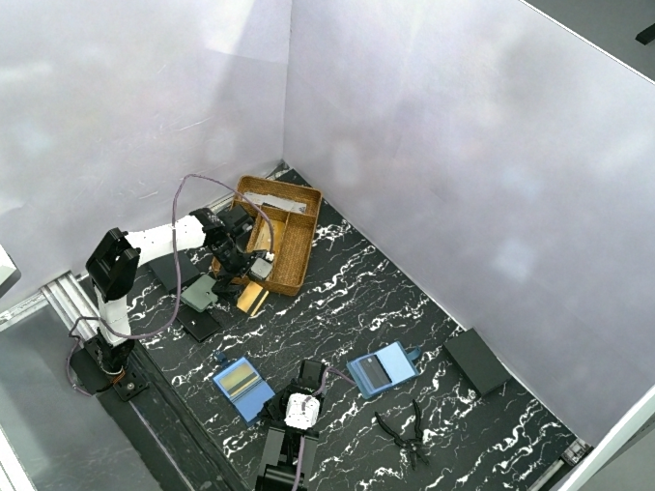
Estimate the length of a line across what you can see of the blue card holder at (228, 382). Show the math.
True size ~ 10.2 cm
Edge pixels: (224, 395), (256, 370)
Size in pixels = sqrt((256 - 224)**2 + (395 - 370)**2) = 41 px
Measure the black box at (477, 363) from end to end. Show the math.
True size ~ 16.1 cm
Edge pixels: (457, 336), (496, 388)
Size in pixels = sqrt((496 - 457)**2 + (388 - 336)**2) = 65 px
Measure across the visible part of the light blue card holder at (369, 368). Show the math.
True size ~ 10.2 cm
Edge pixels: (379, 349), (396, 385)
Size in pixels = sqrt((396 - 379)**2 + (385 - 349)**2) = 40 px
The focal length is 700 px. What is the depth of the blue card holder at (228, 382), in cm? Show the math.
Distance = focal length * true size / size in pixels = 700 * 10.2 / 41 = 174.1 cm
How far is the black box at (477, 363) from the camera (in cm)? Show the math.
Distance = focal length * true size / size in pixels = 700 * 16.1 / 65 = 173.4 cm
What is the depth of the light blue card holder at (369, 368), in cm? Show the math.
Distance = focal length * true size / size in pixels = 700 * 10.2 / 40 = 178.5 cm
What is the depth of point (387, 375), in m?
1.770
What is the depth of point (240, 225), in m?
1.644
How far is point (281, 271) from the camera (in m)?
1.952
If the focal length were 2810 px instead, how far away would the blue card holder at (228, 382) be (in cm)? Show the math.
Distance = focal length * true size / size in pixels = 2810 * 10.2 / 41 = 699.1 cm
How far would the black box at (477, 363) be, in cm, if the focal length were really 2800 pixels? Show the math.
Distance = focal length * true size / size in pixels = 2800 * 16.1 / 65 = 693.5 cm
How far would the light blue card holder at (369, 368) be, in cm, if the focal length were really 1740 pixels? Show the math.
Distance = focal length * true size / size in pixels = 1740 * 10.2 / 40 = 443.7 cm
